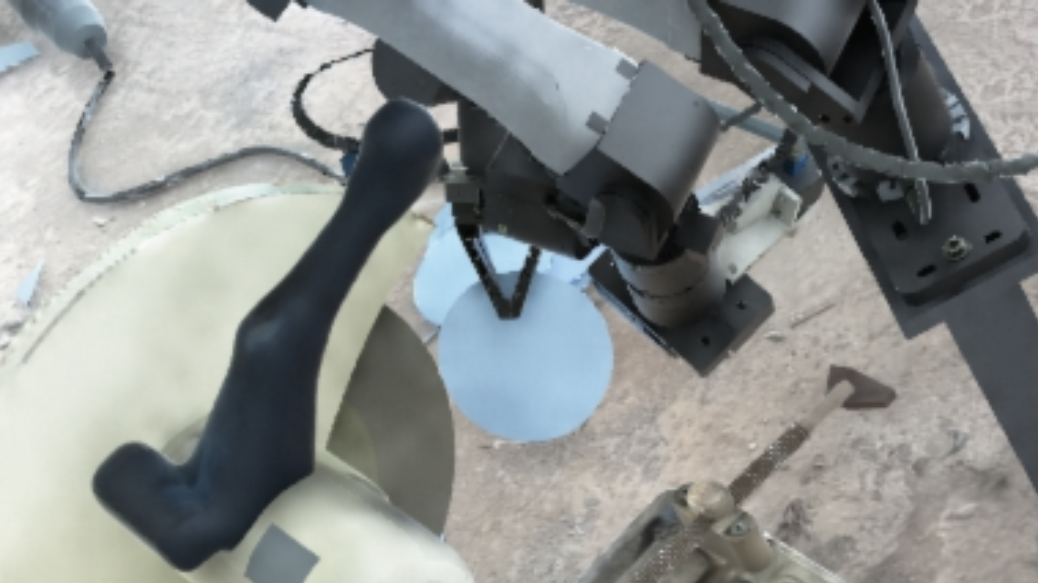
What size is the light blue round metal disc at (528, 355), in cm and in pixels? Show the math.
Physical size ≈ 11.7 cm
Opposite edges: (438, 355), (612, 355)
Apparent size = 612 − 438 = 174 px
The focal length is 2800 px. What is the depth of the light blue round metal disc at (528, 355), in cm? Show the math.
Depth = focal length × physical size ÷ apparent size = 2800 × 11.7 ÷ 174 = 188.3 cm
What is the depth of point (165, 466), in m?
1.420
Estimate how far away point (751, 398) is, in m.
1.863
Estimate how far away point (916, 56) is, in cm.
139.3
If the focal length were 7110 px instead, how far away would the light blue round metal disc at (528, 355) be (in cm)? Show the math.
Depth = focal length × physical size ÷ apparent size = 7110 × 11.7 ÷ 174 = 478.1 cm
